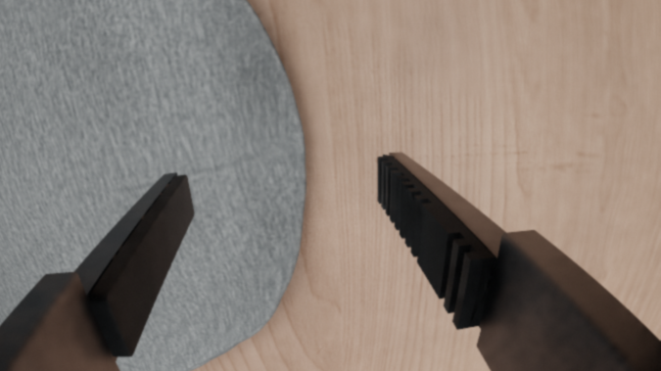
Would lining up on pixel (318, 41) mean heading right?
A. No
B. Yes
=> B
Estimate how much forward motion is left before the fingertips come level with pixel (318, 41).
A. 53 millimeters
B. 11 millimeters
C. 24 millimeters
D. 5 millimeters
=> A
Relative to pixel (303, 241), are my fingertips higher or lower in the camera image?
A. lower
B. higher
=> B
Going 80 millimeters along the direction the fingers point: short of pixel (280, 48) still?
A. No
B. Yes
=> A
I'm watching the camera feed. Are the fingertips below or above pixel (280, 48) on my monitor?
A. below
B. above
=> A
